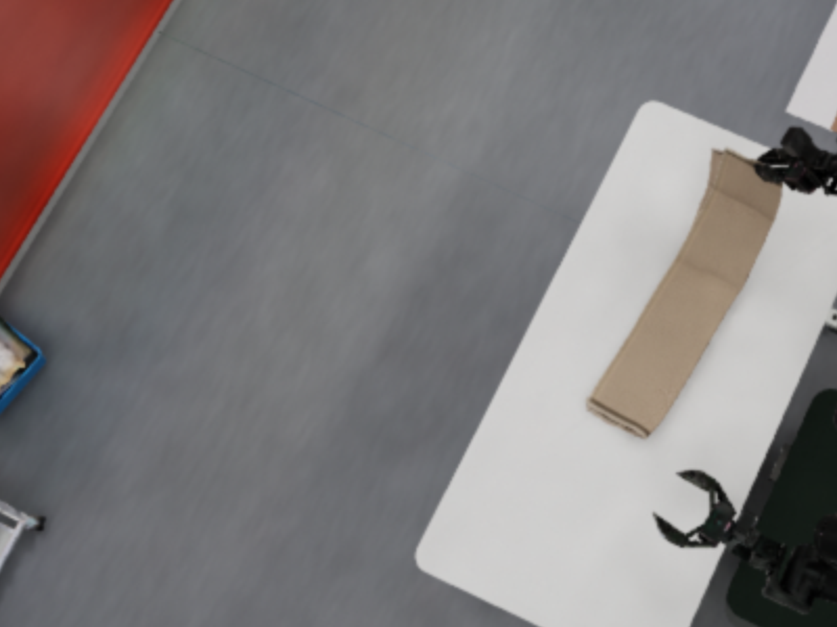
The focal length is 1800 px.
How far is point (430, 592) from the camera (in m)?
4.592
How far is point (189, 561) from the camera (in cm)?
463.5
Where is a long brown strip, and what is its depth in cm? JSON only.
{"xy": [714, 249], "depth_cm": 401.9}
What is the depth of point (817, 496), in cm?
432.9
